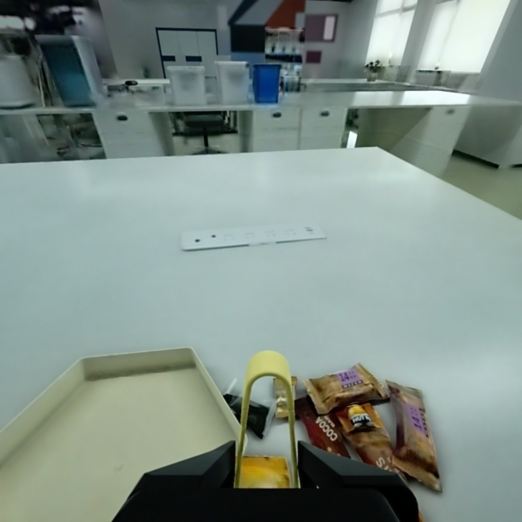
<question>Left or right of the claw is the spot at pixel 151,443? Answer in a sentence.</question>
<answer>For alignment with the spot at pixel 151,443, the direction of travel is left.</answer>
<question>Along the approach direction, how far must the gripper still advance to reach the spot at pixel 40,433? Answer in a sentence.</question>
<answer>Projected onto the approach axis, the distance from the fingertips to the spot at pixel 40,433 comes to 11.6 cm.</answer>
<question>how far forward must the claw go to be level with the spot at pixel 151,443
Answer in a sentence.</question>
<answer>Measured along the approach axis, the fingertips are short of the spot at pixel 151,443 by 11.1 cm.</answer>
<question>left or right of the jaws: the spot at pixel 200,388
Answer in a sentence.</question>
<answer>Aligning the TCP with the spot at pixel 200,388 requires a shift to the left.</answer>
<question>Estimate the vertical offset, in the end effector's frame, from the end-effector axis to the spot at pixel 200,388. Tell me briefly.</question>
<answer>It's 1.9 cm down.</answer>
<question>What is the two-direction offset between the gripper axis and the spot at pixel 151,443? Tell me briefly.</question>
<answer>You'd move 10.6 cm left and 5.4 cm down.</answer>
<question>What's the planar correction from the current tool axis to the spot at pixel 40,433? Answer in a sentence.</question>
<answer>It's 21.4 cm left and 4.8 cm down in the gripper's frame.</answer>
